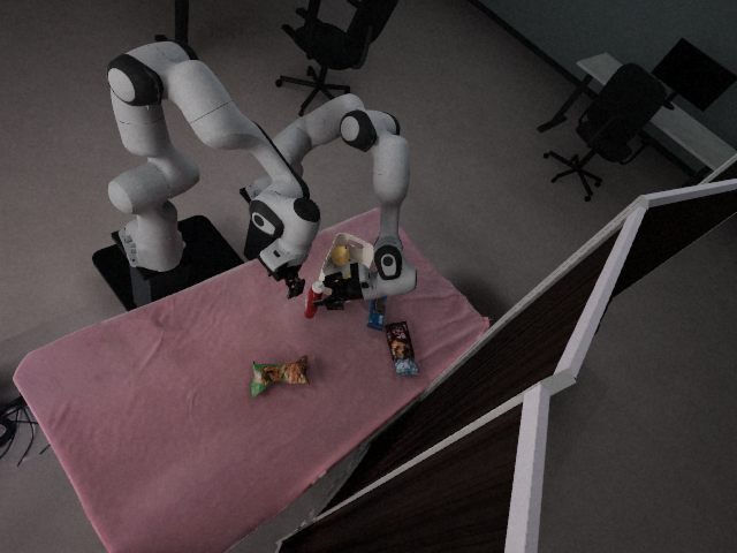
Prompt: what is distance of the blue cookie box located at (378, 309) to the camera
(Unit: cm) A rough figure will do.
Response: 162

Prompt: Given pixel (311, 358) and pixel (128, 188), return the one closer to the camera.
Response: pixel (128, 188)

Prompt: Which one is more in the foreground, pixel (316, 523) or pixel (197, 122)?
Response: pixel (197, 122)

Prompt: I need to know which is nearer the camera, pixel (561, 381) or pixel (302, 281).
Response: pixel (561, 381)

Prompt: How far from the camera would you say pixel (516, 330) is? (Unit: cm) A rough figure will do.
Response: 105

